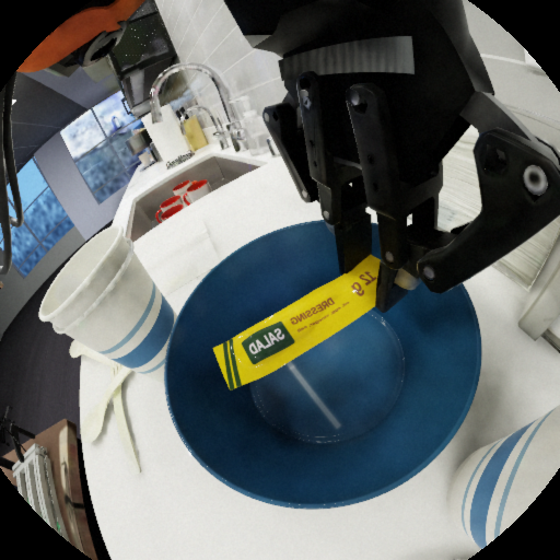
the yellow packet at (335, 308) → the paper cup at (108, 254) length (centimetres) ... 13.2
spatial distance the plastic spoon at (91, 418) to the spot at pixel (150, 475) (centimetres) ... 11.3
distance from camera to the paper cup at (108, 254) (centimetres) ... 10.7
